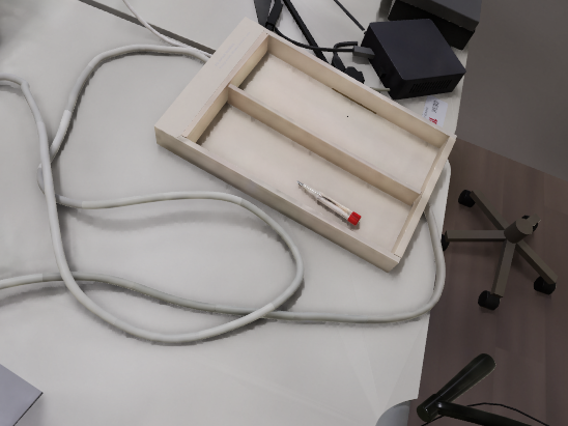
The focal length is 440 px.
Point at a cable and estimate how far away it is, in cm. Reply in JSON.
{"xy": [432, 302], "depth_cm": 44.8}
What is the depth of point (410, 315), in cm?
43.7
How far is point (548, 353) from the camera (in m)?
1.333
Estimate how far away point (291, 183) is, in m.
0.477
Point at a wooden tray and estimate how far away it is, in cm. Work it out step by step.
Location: (281, 116)
Edges: (194, 76), (425, 206)
Span in the image = √((425 - 194)² + (206 - 76)²) = 265 px
Physical span ≈ 28.0 cm
Distance = focal length × physical span / span in the image = 440 × 28.0 / 265 = 46.5 cm
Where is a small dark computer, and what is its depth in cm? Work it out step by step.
Location: (418, 64)
Edges: (377, 21), (441, 93)
Span in the image = √((441 - 377)² + (93 - 21)²) = 96 px
Physical span ≈ 12.7 cm
Distance = focal length × physical span / span in the image = 440 × 12.7 / 96 = 58.2 cm
